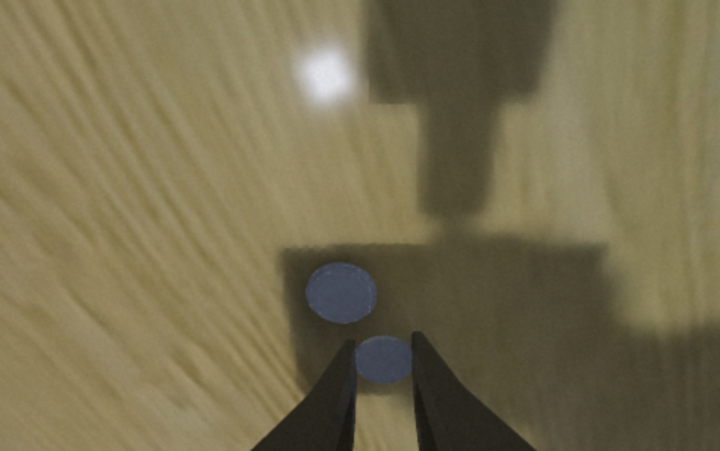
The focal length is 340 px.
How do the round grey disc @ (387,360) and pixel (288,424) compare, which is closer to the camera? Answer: Pixel (288,424)
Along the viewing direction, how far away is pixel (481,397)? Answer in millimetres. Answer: 144mm
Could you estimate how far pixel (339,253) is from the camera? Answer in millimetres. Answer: 119mm
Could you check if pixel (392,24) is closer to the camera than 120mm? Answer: Yes
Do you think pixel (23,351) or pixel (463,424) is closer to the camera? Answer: Pixel (463,424)
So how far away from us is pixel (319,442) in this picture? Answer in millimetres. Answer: 61mm
